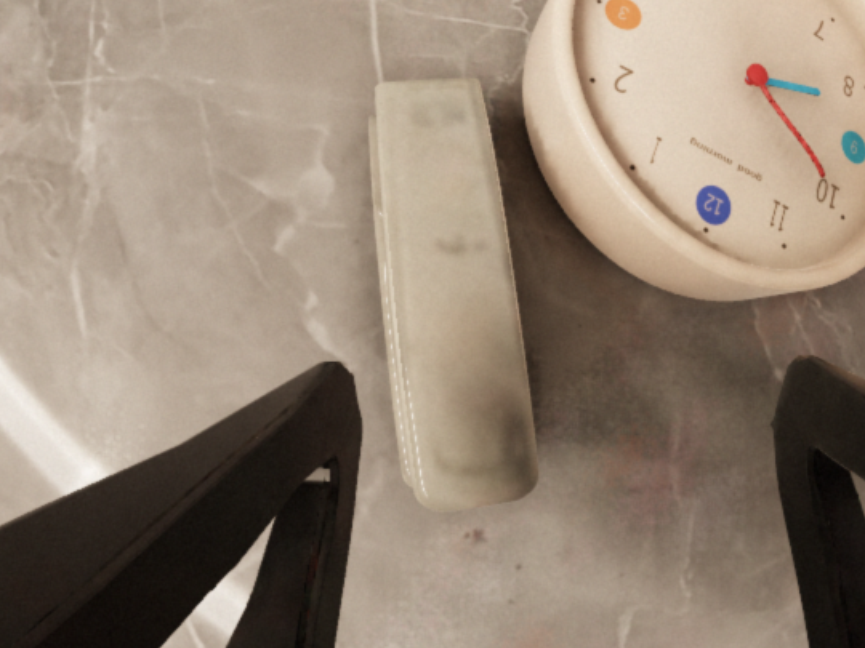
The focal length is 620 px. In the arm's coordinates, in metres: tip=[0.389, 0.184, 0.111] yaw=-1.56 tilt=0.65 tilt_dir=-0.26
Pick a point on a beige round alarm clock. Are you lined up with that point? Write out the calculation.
Beige round alarm clock: at (704, 125)
Going straight down, the gripper lands at: (518, 387)
Offset right in the image ≈ 0.055 m
Offset up in the image ≈ 0.067 m
Image right, in the arm's axes = (cos(yaw), sin(yaw)) = (cos(-1.56), sin(-1.56)) = (0.011, -1.000)
Image up, in the arm's axes = (-sin(yaw), cos(yaw)) = (1.000, 0.011)
Move = offset right * image right + offset up * image up = 0.055 * (0.011, -1.000) + 0.067 * (1.000, 0.011) = (0.068, -0.054) m
Goal = tip + move = (0.389, 0.184) + (0.068, -0.054) = (0.457, 0.130) m
Distance to move = sqrt(0.068^2 + (-0.054)^2) = 0.087 m
Lined up (within 0.02 m)? 0.087 >= 0.02, so no
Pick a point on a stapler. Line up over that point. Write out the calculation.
Stapler: at (490, 440)
Going straight down, the gripper lands at: (518, 387)
Offset right in the image ≈ -0.006 m
Offset up in the image ≈ -0.011 m
Image right, in the arm's axes = (cos(yaw), sin(yaw)) = (cos(-1.56), sin(-1.56)) = (0.011, -1.000)
Image up, in the arm's axes = (-sin(yaw), cos(yaw)) = (1.000, 0.011)
Move = offset right * image right + offset up * image up = -0.006 * (0.011, -1.000) + (-0.011) * (1.000, 0.011) = (-0.011, 0.006) m
Goal = tip + move = (0.389, 0.184) + (-0.011, 0.006) = (0.378, 0.190) m
Distance to move = sqrt((-0.011)^2 + 0.006^2) = 0.013 m
Lined up before the move (within 0.02 m)? 0.013 < 0.02, so yes
